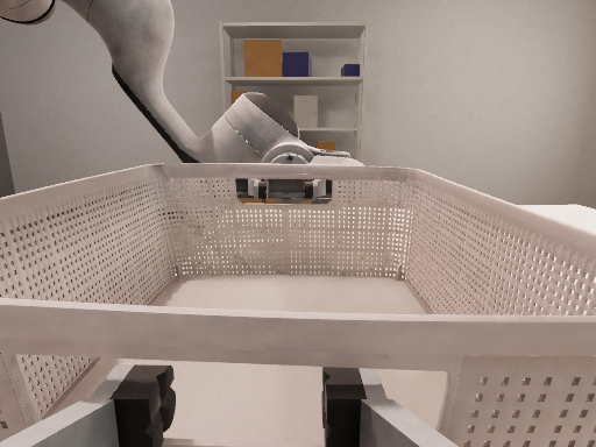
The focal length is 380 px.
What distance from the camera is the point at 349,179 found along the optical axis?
411 mm

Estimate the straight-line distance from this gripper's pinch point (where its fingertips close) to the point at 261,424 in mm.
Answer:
124

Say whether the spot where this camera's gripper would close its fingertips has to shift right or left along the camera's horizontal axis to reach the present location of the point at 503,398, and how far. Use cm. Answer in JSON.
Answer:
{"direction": "right", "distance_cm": 6.7}

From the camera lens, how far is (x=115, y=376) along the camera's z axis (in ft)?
0.321

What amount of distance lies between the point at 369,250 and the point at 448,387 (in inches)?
13.05

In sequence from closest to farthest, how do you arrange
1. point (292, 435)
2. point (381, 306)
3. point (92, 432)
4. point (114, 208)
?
point (92, 432) < point (292, 435) < point (114, 208) < point (381, 306)

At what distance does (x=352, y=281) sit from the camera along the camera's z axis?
1.365 ft

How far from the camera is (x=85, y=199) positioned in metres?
0.282

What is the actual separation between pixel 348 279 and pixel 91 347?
13.58 inches

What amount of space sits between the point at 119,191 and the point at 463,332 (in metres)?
0.320

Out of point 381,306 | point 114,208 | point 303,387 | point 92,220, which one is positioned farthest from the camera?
point 381,306

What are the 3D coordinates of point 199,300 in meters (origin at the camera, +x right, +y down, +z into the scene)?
(-0.096, 0.076, 0.368)

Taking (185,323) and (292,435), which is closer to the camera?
(185,323)

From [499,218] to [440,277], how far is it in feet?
0.334

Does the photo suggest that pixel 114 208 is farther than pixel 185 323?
Yes

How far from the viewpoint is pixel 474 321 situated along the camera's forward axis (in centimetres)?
8.6

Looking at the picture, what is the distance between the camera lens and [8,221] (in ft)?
0.689

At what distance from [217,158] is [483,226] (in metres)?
0.418

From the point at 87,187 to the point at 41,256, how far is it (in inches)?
2.85

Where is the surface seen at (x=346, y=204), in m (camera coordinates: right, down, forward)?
(0.054, -0.021, 0.416)

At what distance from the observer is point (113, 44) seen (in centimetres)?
51.4

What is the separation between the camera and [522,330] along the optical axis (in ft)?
0.285

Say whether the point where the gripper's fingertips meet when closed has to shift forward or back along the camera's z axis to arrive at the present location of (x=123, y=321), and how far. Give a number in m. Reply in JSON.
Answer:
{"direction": "back", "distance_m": 0.021}

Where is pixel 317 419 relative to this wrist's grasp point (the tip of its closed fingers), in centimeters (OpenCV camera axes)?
(2.5, 6.7, 10.7)

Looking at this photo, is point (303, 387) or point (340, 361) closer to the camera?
point (340, 361)

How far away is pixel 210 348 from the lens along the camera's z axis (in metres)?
0.091

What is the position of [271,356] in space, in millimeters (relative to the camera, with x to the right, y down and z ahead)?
(-6, 33, 92)
